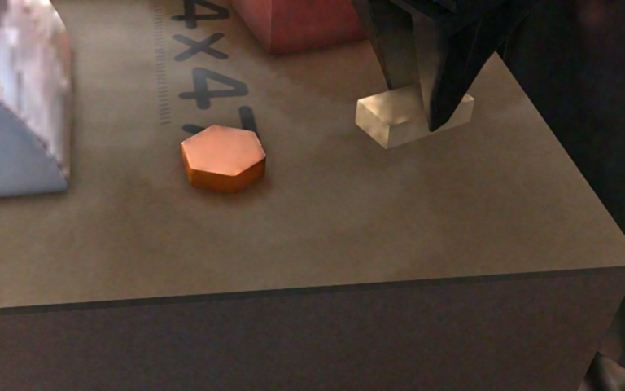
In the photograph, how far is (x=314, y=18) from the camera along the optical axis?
22.56 inches

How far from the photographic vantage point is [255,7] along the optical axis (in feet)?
1.913

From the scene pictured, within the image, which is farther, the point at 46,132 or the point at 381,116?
the point at 46,132

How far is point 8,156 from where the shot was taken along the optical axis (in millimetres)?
419

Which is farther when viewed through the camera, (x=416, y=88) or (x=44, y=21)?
(x=44, y=21)

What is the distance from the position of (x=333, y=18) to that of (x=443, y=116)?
0.728 ft

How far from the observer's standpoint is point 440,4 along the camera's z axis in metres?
0.320

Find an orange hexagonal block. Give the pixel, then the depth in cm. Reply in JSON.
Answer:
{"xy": [237, 151], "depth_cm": 46.1}

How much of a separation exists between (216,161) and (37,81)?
0.379 ft

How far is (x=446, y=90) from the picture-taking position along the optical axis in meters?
0.375

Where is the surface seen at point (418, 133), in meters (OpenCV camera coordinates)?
(0.056, -0.032, 0.390)

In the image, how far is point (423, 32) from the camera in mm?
332

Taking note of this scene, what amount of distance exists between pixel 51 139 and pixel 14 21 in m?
0.072

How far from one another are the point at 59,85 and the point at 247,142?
0.129 meters

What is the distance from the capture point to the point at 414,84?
1.340 ft

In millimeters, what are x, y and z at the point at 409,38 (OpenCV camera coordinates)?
(51, -82, 389)

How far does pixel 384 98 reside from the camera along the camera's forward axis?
39.5 centimetres

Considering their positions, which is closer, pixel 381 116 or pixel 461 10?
pixel 461 10
